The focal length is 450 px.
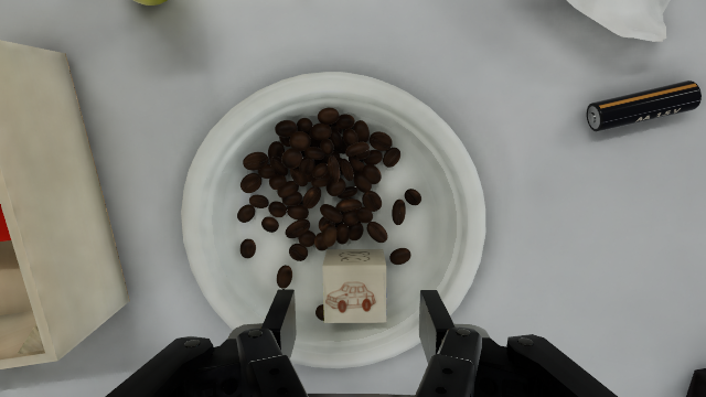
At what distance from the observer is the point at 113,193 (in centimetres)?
23.7

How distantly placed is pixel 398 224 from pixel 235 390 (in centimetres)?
12.1

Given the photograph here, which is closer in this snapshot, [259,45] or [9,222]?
[9,222]

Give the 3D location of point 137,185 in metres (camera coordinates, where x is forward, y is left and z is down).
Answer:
(0.236, 0.113, -0.007)

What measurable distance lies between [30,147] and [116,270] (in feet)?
0.26

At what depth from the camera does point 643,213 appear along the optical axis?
0.24 meters

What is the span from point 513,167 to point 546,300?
0.08 m

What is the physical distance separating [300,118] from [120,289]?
0.13 m

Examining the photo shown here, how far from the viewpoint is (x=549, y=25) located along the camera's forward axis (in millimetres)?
222

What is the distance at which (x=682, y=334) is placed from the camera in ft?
0.83

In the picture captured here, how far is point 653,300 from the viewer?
24.9cm

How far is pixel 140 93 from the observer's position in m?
0.23

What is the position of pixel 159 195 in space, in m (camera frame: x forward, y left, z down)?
(0.237, 0.102, -0.001)

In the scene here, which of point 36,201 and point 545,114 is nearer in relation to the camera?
point 36,201

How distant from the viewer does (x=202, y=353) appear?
0.442 ft

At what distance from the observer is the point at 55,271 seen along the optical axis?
194 mm

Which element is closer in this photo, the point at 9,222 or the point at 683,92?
the point at 9,222
